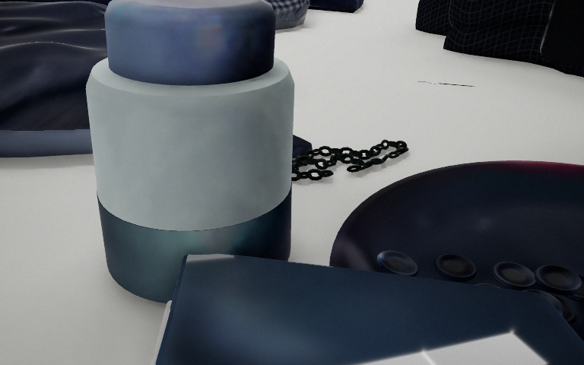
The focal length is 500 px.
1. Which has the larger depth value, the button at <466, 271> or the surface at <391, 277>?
As for the button at <466, 271> and the surface at <391, 277>, the farther away is the button at <466, 271>.
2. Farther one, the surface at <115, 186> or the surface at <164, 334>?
Between the surface at <115, 186> and the surface at <164, 334>, the one lying at greater depth is the surface at <115, 186>.
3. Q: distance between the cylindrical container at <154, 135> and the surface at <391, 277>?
Measured point to point, the cylindrical container at <154, 135> and the surface at <391, 277> are 10.5 centimeters apart.
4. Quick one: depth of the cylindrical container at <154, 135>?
The depth of the cylindrical container at <154, 135> is 17.4 centimeters.
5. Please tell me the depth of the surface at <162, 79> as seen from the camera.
The camera is separated from the surface at <162, 79> by 17.4 centimeters.
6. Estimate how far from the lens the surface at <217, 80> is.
The distance from the camera to the surface at <217, 80> is 17.7 centimeters.
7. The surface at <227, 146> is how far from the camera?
The surface at <227, 146> sits 18.0 centimeters from the camera.
